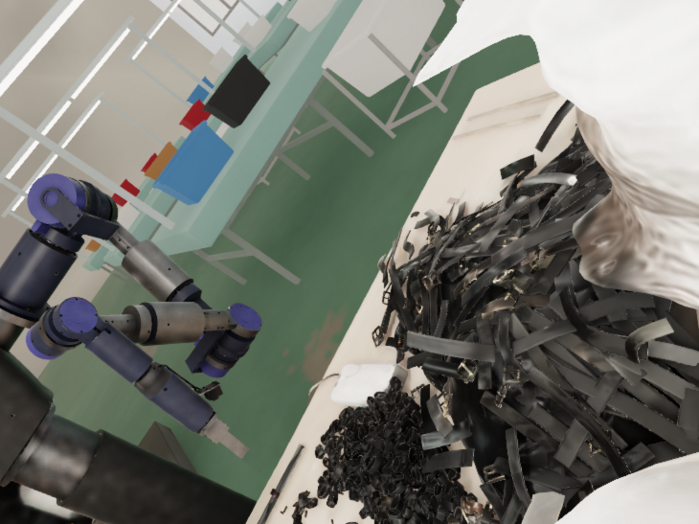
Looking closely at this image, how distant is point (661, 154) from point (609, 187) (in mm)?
259

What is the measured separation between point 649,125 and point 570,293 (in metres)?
0.212

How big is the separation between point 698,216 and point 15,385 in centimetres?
109.3

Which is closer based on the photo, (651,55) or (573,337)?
(651,55)

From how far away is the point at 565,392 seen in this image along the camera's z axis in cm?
49.2

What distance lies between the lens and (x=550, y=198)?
2.519 feet

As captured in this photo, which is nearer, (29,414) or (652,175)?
(652,175)

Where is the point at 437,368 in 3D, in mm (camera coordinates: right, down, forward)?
(99, 120, 631)

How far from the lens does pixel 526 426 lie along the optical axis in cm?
53.7

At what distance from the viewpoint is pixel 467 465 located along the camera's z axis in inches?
22.19

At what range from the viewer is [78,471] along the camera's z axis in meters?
1.082

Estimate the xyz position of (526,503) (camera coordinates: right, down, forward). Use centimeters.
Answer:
(16.0, 21.9, 50.4)

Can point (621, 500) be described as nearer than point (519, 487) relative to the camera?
Yes

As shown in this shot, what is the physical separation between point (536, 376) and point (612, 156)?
21.0 cm

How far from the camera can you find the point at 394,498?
27.22 inches

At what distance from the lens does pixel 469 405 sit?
1.997 feet

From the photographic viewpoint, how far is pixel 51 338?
2.561ft

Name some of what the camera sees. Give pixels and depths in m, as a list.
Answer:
- dark strap (434, 401): 0.653 m
- white rounded box (354, 386): 0.883 m
